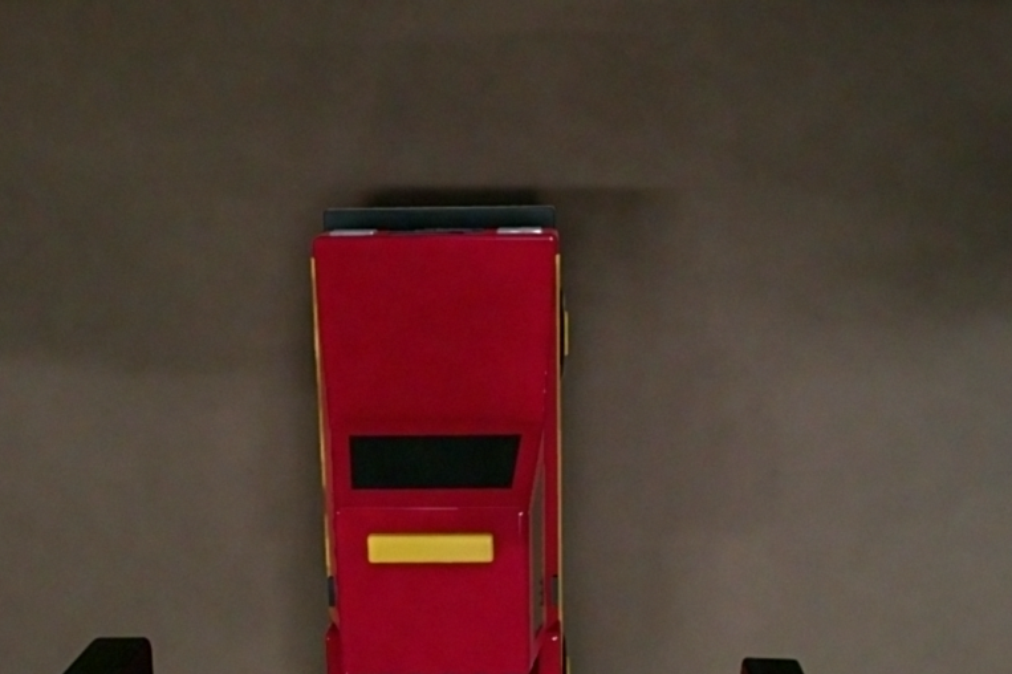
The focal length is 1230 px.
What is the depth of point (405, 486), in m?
0.21
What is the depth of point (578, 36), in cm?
23.2
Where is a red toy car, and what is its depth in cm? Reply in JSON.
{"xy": [401, 364], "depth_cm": 22.0}
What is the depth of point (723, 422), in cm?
24.7
